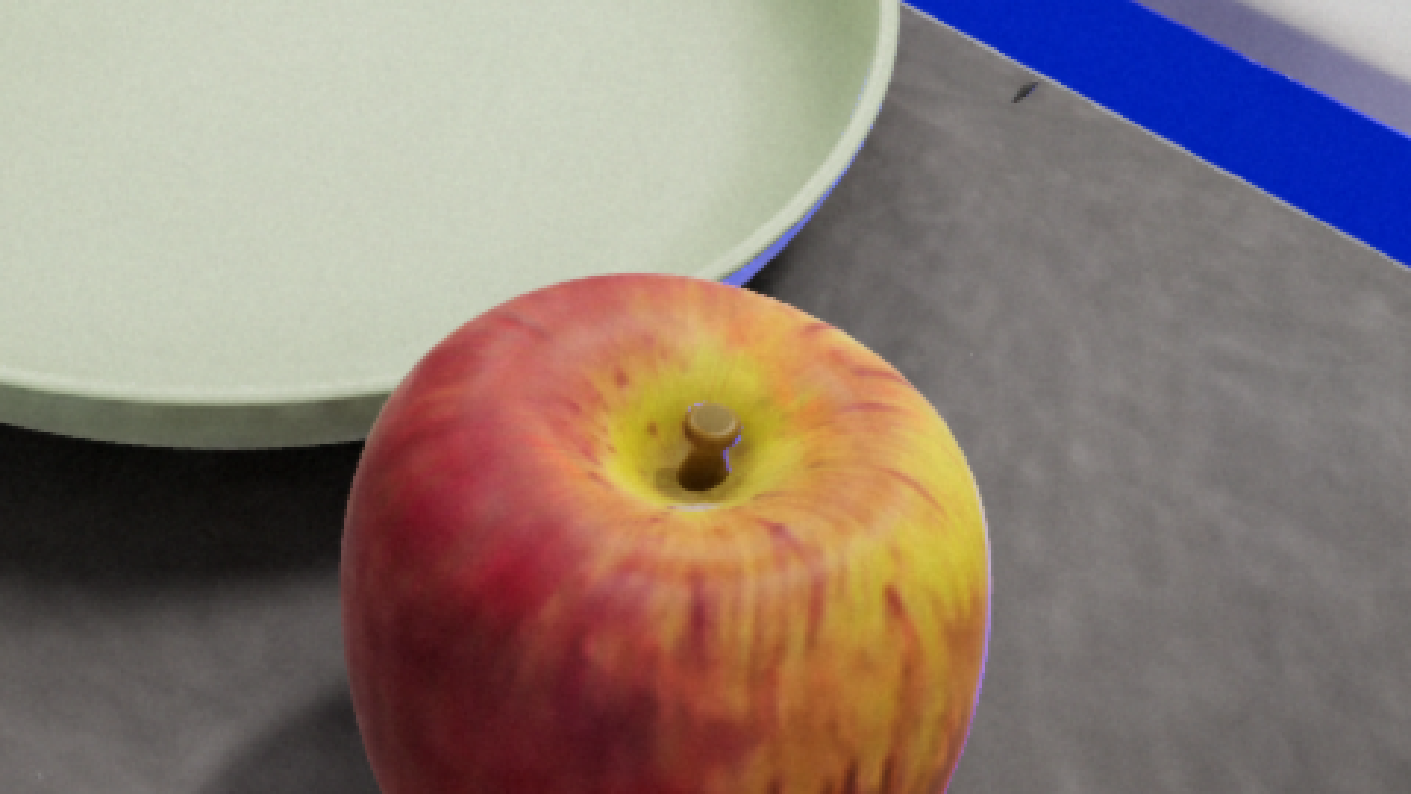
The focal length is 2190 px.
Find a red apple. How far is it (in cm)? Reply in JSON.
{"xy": [780, 595], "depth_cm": 20.6}
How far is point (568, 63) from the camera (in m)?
0.356
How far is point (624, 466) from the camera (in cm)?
22.4
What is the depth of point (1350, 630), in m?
0.297
